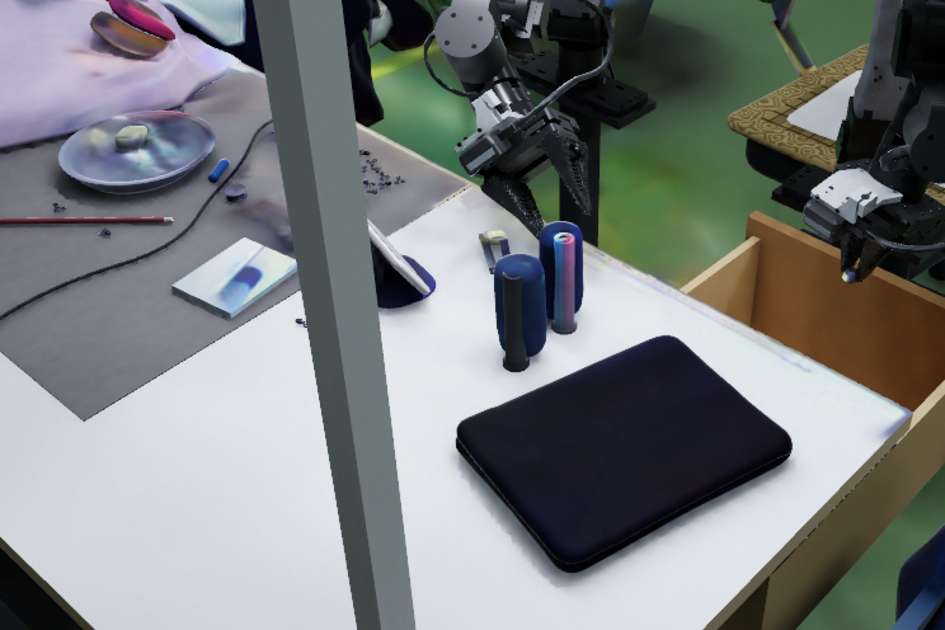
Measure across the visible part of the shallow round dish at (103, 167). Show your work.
Real size: about 16.2 cm
Edge pixels: (61, 167), (215, 136)
Size in pixels = sqrt((215 - 61)^2 + (167 - 136)^2) = 157 px
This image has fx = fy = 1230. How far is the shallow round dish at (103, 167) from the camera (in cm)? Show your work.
Depth = focal length * real size / size in pixels = 1230 * 16.2 / 157 = 126.9 cm
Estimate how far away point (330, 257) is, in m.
0.45
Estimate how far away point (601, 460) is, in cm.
99.4
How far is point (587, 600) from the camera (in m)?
0.92
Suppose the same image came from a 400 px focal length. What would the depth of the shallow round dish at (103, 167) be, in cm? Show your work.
Depth = focal length * real size / size in pixels = 400 * 16.2 / 157 = 41.3 cm
